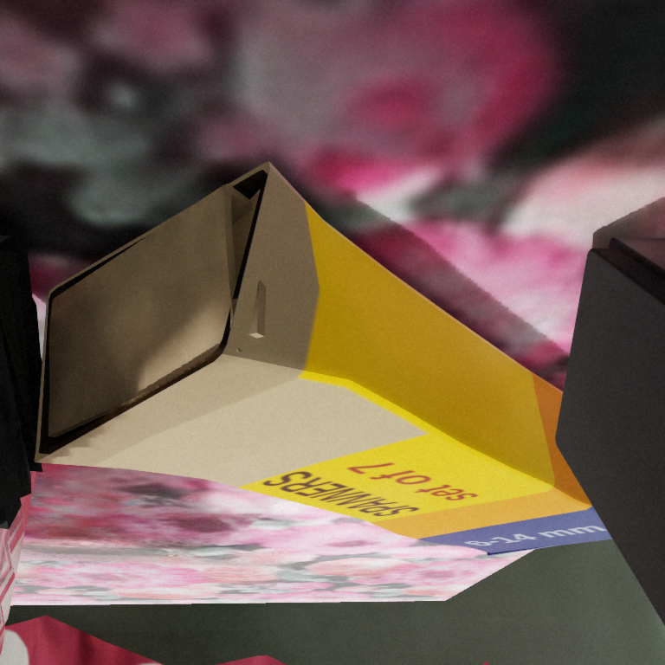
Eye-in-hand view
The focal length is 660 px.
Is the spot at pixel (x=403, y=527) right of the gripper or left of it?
Going by the photo, right.
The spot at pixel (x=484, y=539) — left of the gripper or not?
no
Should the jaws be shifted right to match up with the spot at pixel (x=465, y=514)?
yes
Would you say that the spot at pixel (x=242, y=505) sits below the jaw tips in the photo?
Yes.
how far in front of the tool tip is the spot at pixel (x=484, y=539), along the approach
The spot at pixel (x=484, y=539): 31 millimeters.
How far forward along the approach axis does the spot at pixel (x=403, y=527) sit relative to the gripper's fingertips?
Estimated 22 millimeters.
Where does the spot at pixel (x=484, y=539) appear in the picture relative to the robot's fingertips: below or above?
In the picture, the spot at pixel (x=484, y=539) is below the robot's fingertips.
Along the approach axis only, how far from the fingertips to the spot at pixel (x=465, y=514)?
15 millimeters or so.
